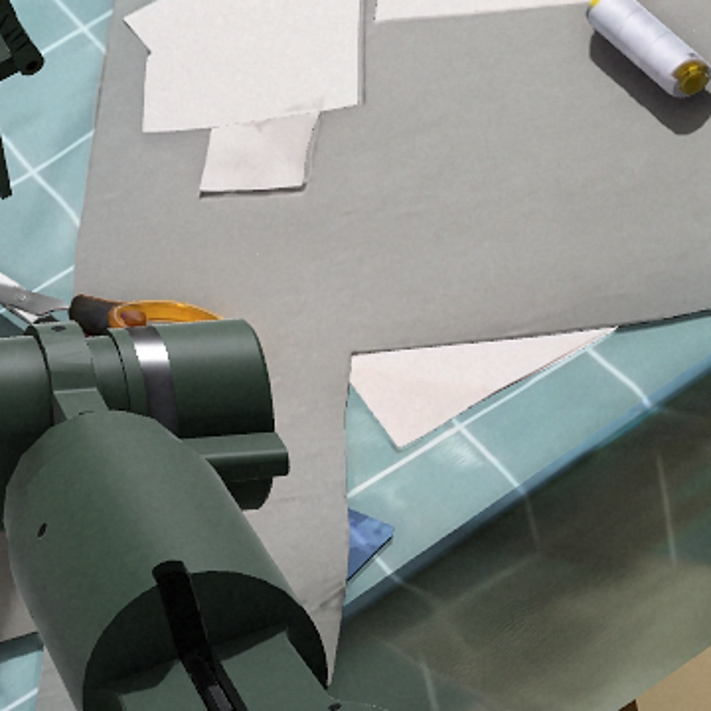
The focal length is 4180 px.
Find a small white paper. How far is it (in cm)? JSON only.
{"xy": [253, 158], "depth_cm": 177.3}
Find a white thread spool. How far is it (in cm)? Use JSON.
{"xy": [642, 32], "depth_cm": 174.3}
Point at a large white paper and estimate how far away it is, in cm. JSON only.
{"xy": [413, 409], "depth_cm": 166.3}
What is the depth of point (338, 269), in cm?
172.2
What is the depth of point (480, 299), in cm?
169.3
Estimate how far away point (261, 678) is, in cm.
123.6
